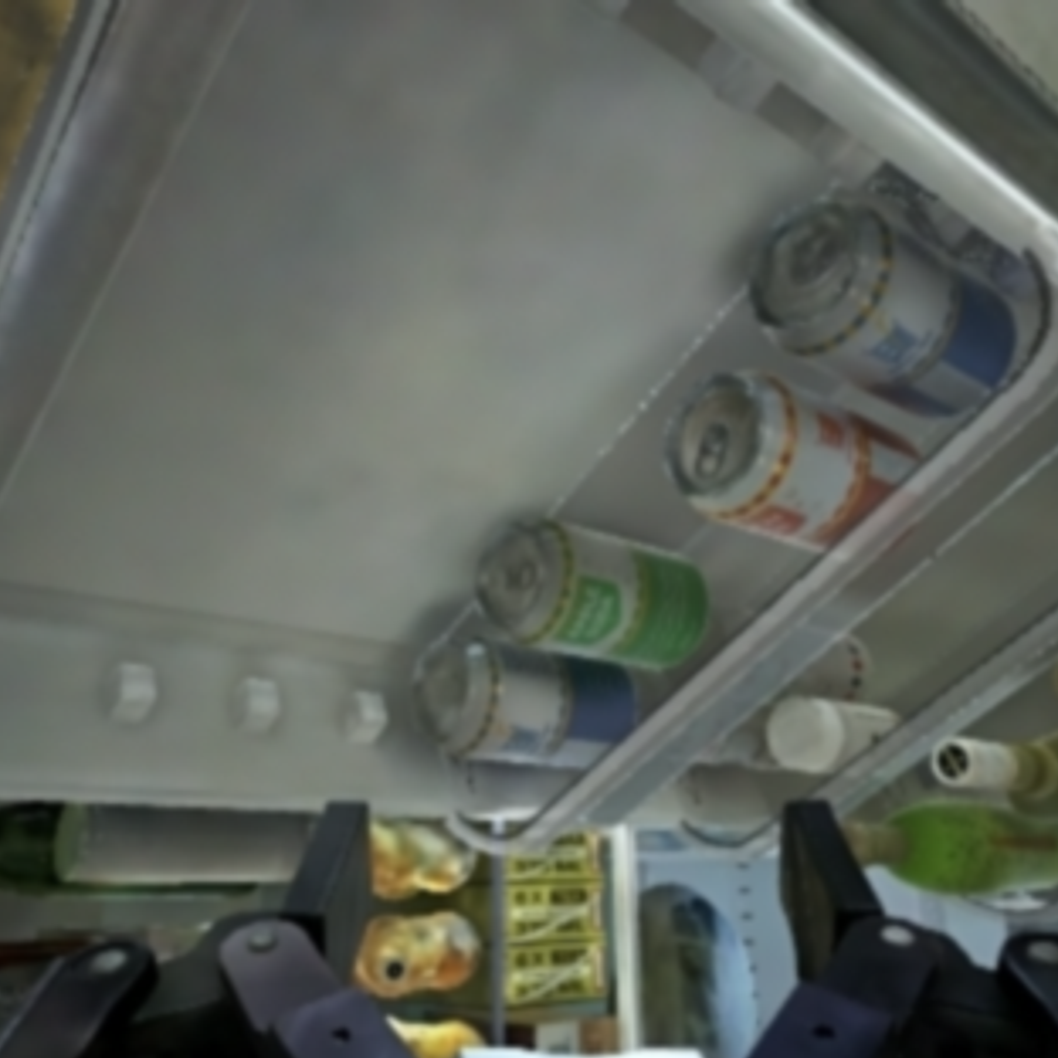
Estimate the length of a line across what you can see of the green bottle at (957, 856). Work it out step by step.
Physical span ≈ 6.4 cm
Edges: (957, 800), (957, 894)
Apparent span = 894 - 800 = 94 px
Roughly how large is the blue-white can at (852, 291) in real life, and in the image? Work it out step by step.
Physical span ≈ 12.5 cm
Edges: (759, 245), (1008, 369)
Apparent span = sqrt((1008 - 759)^2 + (369 - 245)^2) = 278 px
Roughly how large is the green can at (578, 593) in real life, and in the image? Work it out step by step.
Physical span ≈ 12.7 cm
Edges: (478, 566), (704, 628)
Apparent span = sqrt((704 - 478)^2 + (628 - 566)^2) = 234 px
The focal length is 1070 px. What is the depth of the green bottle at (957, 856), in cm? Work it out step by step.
Distance from the camera = focal length * physical span / apparent span = 1070 * 6.4 / 94 = 72.9 cm
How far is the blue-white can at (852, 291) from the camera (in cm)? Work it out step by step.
Distance from the camera = focal length * physical span / apparent span = 1070 * 12.5 / 278 = 48.1 cm
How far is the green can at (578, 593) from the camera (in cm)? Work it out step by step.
Distance from the camera = focal length * physical span / apparent span = 1070 * 12.7 / 234 = 58.1 cm
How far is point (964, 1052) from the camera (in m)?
0.15
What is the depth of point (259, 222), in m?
0.39
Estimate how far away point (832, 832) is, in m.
0.18
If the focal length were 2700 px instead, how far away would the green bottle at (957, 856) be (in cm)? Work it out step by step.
Distance from the camera = focal length * physical span / apparent span = 2700 * 6.4 / 94 = 183.8 cm
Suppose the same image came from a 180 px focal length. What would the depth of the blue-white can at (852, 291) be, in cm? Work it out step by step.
Distance from the camera = focal length * physical span / apparent span = 180 * 12.5 / 278 = 8.1 cm
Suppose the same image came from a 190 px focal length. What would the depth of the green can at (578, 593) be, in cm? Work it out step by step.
Distance from the camera = focal length * physical span / apparent span = 190 * 12.7 / 234 = 10.3 cm
